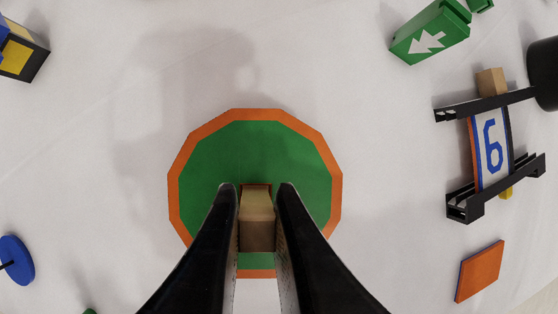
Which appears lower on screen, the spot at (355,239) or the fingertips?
the spot at (355,239)
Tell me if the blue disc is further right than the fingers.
no
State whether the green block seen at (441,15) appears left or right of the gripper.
right
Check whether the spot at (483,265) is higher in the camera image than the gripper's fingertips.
no
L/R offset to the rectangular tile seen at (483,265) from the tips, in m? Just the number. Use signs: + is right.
+0.233
